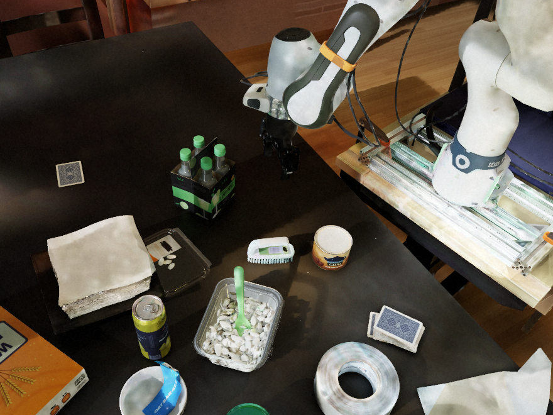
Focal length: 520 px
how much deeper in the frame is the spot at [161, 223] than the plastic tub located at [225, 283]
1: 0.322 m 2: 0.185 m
2
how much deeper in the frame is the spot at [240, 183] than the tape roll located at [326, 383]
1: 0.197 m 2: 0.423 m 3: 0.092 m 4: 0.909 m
2
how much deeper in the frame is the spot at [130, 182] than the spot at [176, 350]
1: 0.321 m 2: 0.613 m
1
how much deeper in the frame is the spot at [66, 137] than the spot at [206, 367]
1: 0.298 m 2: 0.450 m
2
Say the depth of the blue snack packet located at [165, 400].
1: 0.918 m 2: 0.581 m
1
